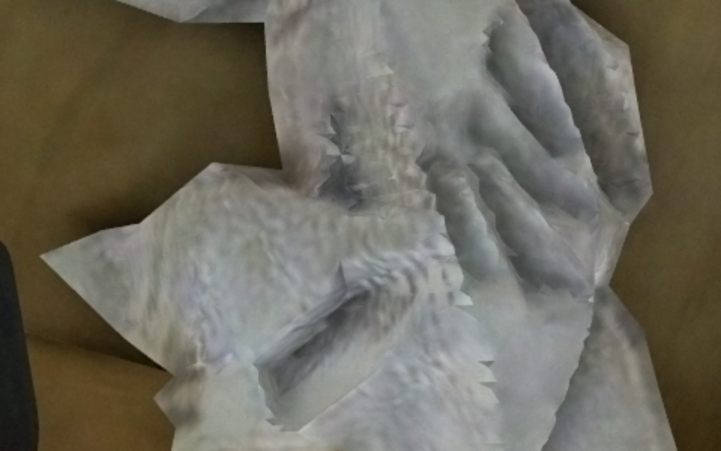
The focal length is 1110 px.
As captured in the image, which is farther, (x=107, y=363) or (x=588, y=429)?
(x=107, y=363)

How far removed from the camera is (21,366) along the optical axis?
0.10 metres

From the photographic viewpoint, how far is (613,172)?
12.8 cm

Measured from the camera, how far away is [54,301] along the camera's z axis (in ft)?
0.58

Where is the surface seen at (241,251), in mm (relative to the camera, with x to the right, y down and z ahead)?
(-14, 3, 129)

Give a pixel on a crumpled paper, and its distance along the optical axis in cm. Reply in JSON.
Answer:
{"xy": [460, 143], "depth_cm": 11.9}

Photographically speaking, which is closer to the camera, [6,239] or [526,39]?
[526,39]

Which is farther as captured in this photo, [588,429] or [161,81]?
[161,81]

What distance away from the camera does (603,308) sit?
128mm

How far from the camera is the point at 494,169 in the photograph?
11.6cm

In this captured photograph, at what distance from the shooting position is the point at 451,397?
4.59 inches

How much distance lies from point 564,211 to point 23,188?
0.09 metres

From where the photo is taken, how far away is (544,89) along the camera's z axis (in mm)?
121

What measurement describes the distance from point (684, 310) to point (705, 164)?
0.02 m

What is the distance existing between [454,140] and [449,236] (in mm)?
11

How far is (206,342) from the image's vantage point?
132 mm

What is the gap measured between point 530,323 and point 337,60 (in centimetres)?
3.6

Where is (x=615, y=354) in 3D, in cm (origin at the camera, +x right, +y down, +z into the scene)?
(2.9, 1.5, 12.6)
